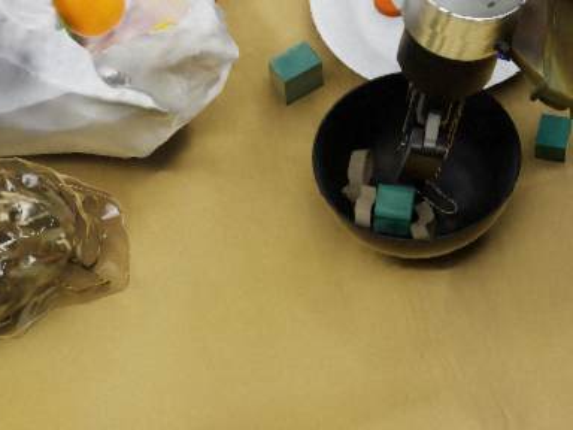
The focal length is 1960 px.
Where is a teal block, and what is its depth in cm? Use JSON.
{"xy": [400, 217], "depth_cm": 161.7}
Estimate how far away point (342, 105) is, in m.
1.64
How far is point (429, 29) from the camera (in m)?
1.40
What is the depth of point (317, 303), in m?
1.61
